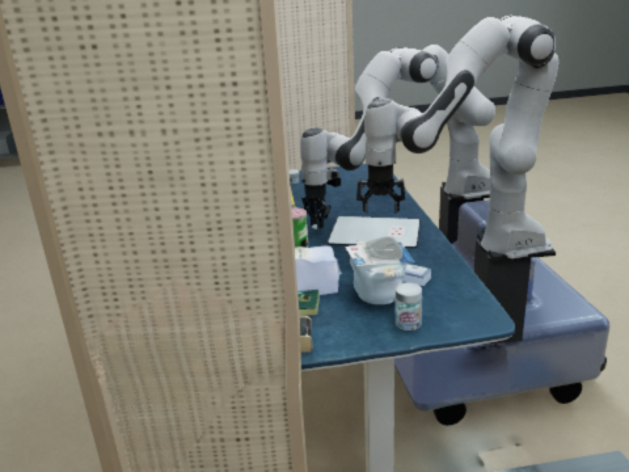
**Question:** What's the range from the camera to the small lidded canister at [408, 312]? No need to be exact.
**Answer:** 1.6 m

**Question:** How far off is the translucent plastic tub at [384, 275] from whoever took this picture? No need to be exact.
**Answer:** 1.7 m

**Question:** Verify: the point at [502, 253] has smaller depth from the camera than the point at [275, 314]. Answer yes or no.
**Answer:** no

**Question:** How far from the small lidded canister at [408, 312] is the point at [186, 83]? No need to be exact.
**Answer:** 0.8 m

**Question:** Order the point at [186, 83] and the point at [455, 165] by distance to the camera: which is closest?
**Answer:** the point at [186, 83]

